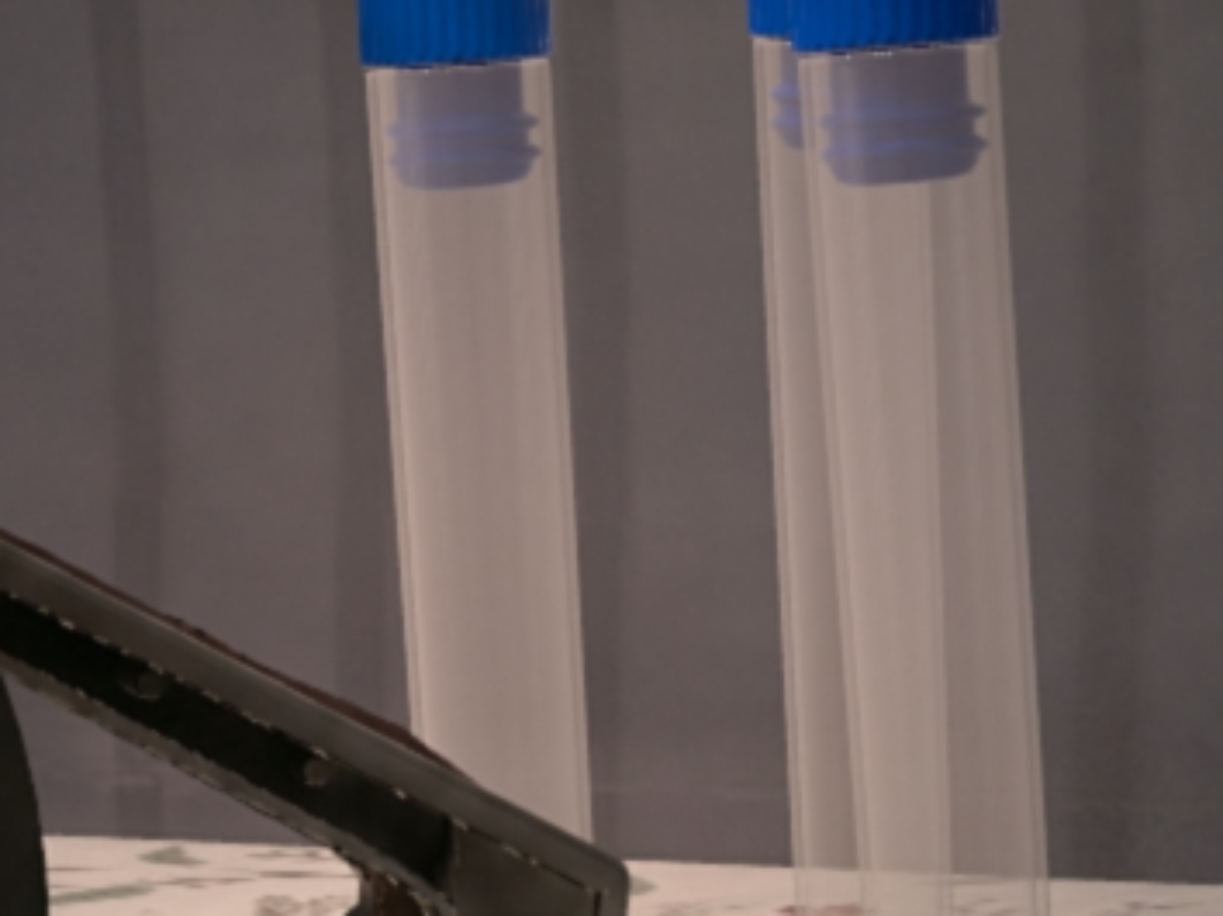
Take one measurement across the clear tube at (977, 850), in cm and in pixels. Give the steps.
Actual size: about 1.4 cm
Edges: (857, 859), (1046, 846)
Size in the image = sqrt((1046 - 857)^2 + (859 - 846)^2) = 189 px
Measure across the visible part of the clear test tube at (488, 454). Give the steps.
Actual size: about 1.4 cm
Edges: (394, 460), (570, 450)
Size in the image = sqrt((570 - 394)^2 + (460 - 450)^2) = 176 px
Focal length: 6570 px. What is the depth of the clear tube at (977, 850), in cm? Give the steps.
Depth = focal length * actual size / size in the image = 6570 * 1.4 / 189 = 48.7 cm
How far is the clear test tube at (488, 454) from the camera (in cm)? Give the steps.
Depth = focal length * actual size / size in the image = 6570 * 1.4 / 176 = 52.3 cm
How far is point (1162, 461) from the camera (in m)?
1.149
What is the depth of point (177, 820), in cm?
129.6
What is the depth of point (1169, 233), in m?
1.143
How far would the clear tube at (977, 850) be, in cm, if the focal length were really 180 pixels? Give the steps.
Depth = focal length * actual size / size in the image = 180 * 1.4 / 189 = 1.3 cm
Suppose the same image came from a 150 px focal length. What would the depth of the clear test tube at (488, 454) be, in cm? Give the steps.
Depth = focal length * actual size / size in the image = 150 * 1.4 / 176 = 1.2 cm
